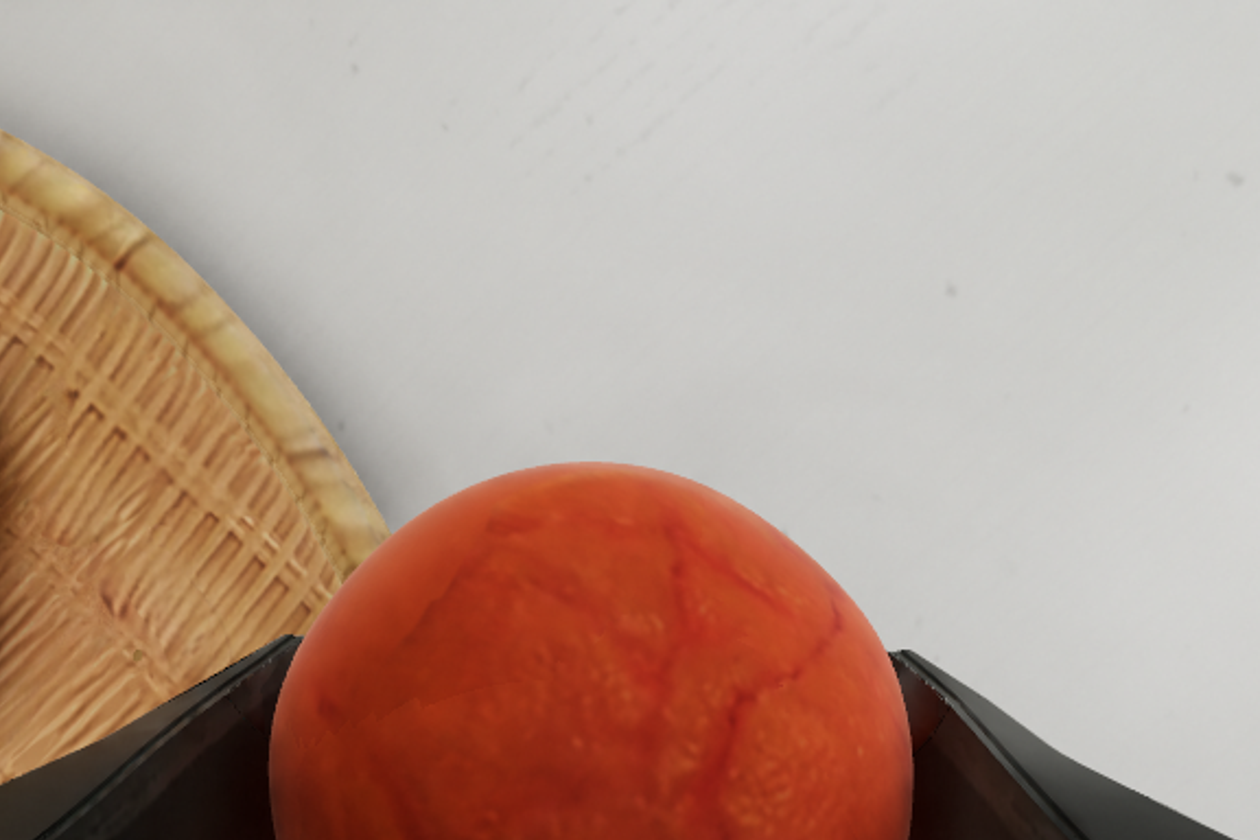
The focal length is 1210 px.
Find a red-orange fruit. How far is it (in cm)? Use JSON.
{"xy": [521, 834], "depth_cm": 9.7}
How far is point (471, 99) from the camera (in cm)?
24.1
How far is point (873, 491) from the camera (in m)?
0.253
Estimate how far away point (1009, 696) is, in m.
0.262
